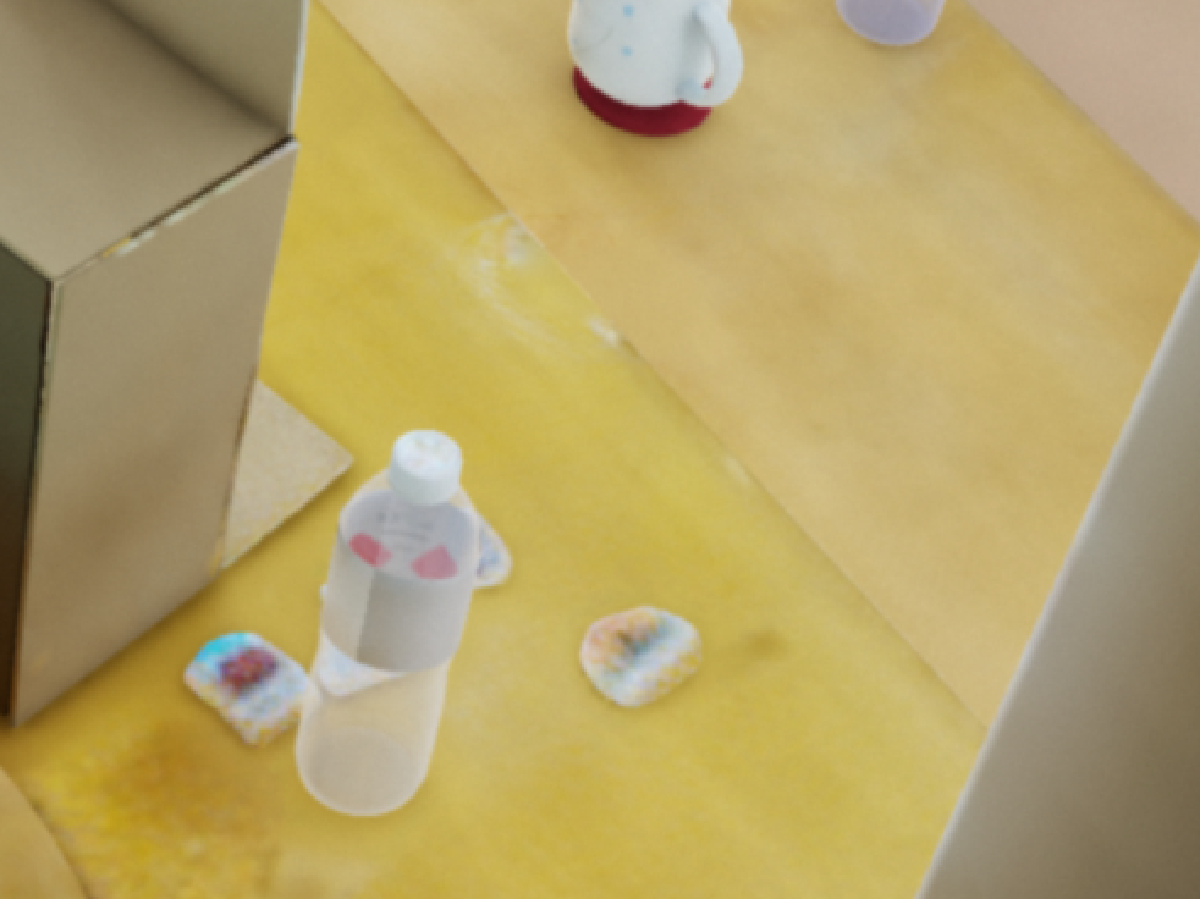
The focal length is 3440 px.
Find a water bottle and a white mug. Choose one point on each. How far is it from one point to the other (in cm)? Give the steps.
Water bottle: at (372, 660), depth ≈ 156.4 cm
White mug: at (653, 35), depth ≈ 206.4 cm
Offset in the image plane ≈ 35.0 cm
Depth offset = 206.4 − 156.4 = 50.0 cm
Distance = √(offset in the image plane² + depth offset²) = √(35.0² + 50.0²) = 61.0 cm
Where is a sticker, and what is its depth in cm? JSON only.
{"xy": [648, 651], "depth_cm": 176.2}
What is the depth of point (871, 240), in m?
2.10
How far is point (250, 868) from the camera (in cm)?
161.8
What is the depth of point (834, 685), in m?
1.78
